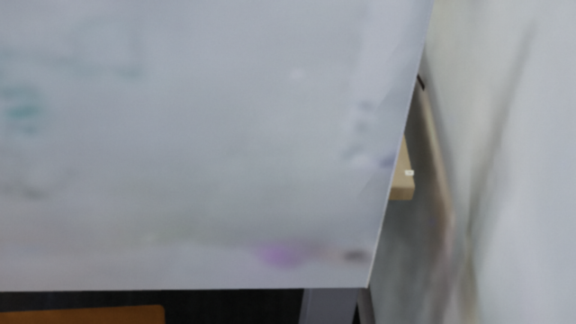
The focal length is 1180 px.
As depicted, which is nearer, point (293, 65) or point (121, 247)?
point (293, 65)

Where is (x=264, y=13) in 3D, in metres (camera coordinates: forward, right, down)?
(1.309, -0.027, -0.166)

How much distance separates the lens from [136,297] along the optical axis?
242.1cm

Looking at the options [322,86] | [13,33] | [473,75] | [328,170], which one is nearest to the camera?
[13,33]

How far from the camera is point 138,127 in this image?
4.659 ft

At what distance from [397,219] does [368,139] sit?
2.206 feet

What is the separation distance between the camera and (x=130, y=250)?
62.45 inches

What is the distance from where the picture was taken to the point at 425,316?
1.91 meters

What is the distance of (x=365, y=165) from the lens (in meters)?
1.50

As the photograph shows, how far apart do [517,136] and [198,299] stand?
44.80 inches

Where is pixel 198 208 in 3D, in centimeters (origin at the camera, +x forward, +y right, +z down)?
(153.6, -11.7, 6.1)

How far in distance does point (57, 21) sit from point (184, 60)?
151 mm

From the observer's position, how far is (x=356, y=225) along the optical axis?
1.59m

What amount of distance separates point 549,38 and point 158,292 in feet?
4.28

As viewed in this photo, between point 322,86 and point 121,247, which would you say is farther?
point 121,247

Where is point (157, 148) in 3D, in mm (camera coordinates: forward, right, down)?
(1450, -160, -16)

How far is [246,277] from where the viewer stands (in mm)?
1651

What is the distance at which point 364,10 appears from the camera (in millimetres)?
1319

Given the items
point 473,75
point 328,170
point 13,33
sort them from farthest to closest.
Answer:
point 473,75 → point 328,170 → point 13,33

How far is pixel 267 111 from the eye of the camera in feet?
4.66

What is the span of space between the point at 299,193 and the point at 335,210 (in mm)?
62

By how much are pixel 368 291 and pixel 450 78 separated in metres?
0.72
